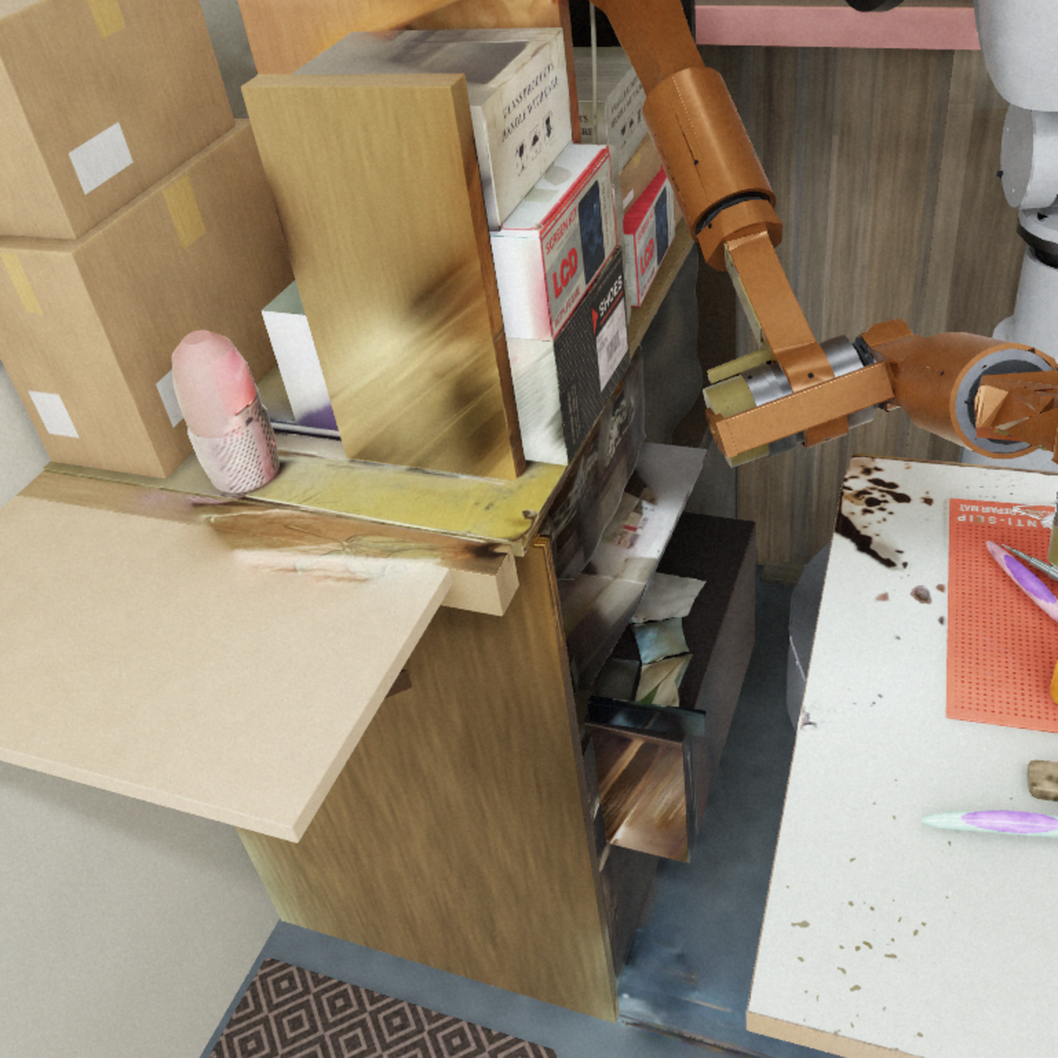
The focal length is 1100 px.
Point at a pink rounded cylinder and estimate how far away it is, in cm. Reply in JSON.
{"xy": [229, 397], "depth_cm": 94.9}
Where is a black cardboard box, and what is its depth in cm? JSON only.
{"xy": [580, 354], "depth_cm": 96.6}
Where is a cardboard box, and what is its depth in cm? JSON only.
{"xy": [520, 135], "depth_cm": 85.9}
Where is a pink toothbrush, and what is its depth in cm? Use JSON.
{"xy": [1043, 595], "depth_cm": 67.4}
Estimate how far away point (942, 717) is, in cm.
62.9
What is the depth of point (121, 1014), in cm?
133.5
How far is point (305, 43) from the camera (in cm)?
101.3
